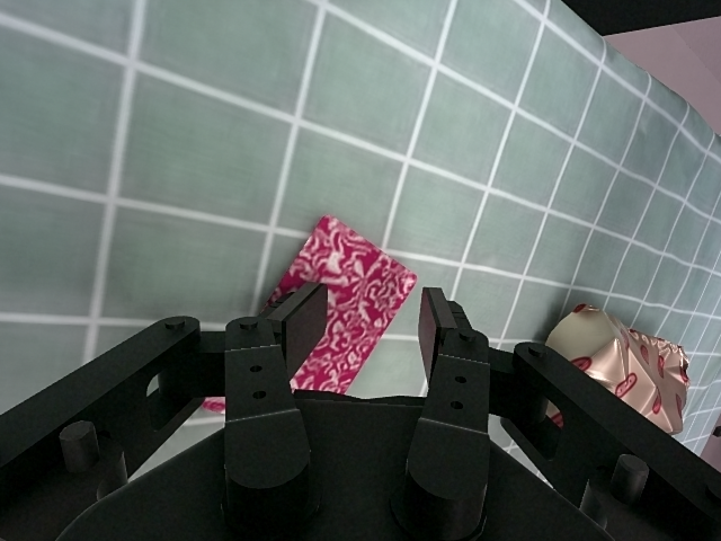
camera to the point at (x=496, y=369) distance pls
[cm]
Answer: 10.7 cm
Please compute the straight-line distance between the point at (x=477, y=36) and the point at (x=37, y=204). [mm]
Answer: 160 mm
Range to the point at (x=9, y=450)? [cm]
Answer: 6.9 cm
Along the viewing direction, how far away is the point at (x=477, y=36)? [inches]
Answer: 6.3 in
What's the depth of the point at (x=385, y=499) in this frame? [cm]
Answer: 6.3 cm
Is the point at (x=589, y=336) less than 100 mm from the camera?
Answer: no
